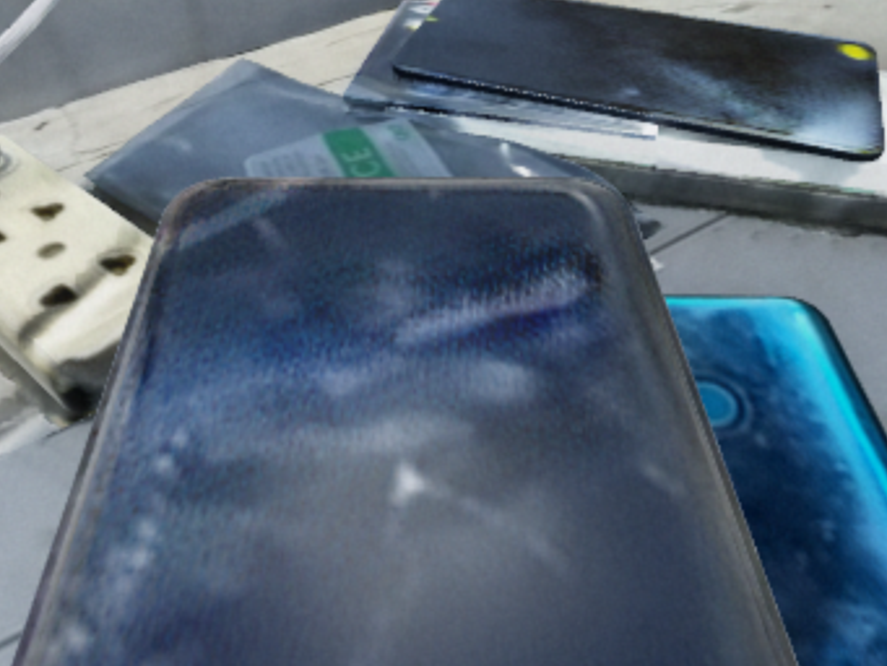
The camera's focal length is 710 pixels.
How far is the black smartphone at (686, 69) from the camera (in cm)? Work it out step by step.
Actual span: about 15.2 cm
Endpoints: (421, 22), (881, 105)
Span in the image = sqrt((881 - 421)^2 + (105 - 22)^2) = 467 px
Distance = focal length * actual span / span in the image = 710 * 15.2 / 467 = 23.1 cm
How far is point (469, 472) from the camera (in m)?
0.09
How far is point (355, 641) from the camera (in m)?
0.08
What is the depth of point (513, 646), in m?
0.08
